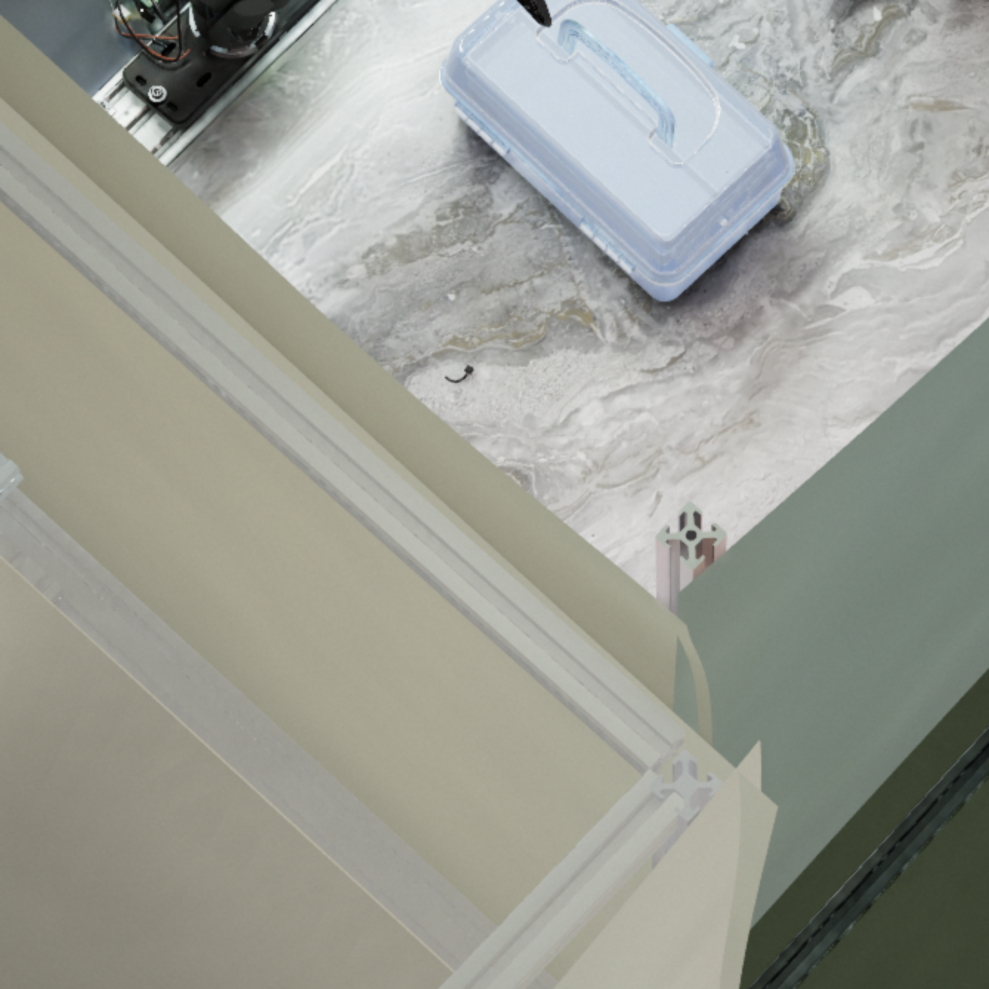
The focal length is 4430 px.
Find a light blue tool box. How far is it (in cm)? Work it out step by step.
Pixel: (668, 209)
Opposite edges: (494, 2), (743, 235)
Apparent size = √((743 − 494)² + (235 − 2)²) = 341 px
Actual size ≈ 27.0 cm
Distance from the camera = focal length × actual size / apparent size = 4430 × 27.0 / 341 = 350.8 cm
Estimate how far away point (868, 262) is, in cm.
358.5
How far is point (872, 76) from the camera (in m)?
3.638
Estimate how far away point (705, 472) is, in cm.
352.5
